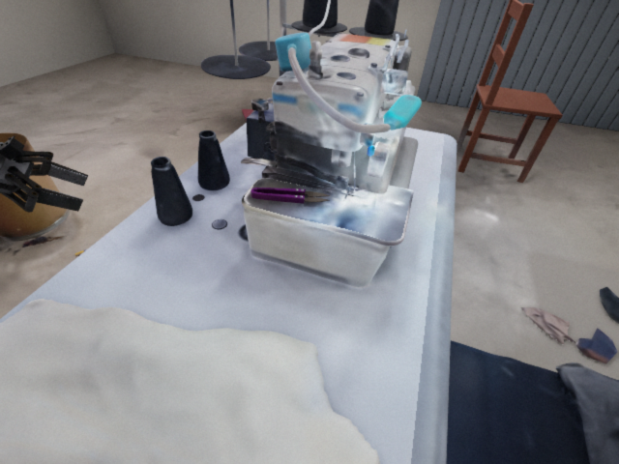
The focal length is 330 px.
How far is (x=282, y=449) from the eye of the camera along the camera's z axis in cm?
27.8

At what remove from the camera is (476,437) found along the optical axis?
22.63 inches

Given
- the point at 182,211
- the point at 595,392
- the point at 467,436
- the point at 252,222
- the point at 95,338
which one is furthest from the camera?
the point at 595,392

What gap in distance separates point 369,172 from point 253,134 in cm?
22.0

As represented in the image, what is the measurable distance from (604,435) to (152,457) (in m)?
0.710

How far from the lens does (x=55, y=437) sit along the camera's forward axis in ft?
0.893

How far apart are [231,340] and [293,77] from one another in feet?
1.015

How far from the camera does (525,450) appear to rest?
563 millimetres

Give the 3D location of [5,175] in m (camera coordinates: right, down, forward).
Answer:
(-0.454, -0.084, 0.486)

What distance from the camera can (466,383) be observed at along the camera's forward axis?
0.643m

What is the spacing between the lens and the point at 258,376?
32.4 cm

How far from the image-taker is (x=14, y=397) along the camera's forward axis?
0.294 metres

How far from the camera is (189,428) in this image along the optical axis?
0.929 ft

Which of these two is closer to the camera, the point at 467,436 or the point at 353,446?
the point at 353,446

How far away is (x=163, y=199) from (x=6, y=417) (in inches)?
12.35

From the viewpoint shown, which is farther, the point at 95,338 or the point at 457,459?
the point at 457,459

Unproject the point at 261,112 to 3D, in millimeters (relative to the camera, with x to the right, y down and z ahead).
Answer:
(-61, -152, 416)
